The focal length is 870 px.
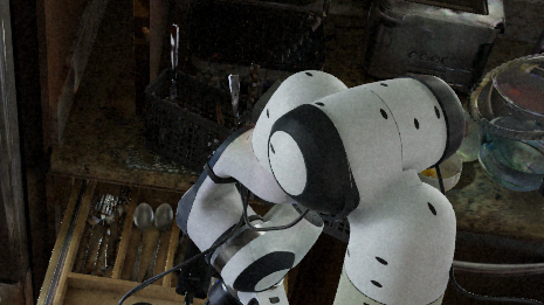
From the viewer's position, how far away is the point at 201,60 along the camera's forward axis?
1.81 meters

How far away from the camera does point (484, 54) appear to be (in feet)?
6.24

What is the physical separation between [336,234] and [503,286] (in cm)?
47.9

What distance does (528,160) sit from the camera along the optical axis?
6.019ft

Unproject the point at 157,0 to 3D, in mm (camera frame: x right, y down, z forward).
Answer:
(-230, -305, 1737)

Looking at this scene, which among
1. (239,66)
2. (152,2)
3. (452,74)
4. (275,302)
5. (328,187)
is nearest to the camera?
(328,187)

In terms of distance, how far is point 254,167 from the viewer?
3.427 feet

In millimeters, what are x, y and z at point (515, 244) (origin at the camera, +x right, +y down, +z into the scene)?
(488, 186, 1797)

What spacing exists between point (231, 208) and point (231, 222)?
0.02 m

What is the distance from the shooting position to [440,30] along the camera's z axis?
1.87 metres

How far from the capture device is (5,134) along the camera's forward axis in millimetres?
1431

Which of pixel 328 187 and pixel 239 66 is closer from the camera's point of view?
pixel 328 187

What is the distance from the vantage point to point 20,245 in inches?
64.96

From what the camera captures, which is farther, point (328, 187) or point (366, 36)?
point (366, 36)

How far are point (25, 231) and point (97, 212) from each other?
0.15 metres

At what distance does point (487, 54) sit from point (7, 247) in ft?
3.52

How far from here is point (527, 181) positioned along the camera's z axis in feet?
5.65
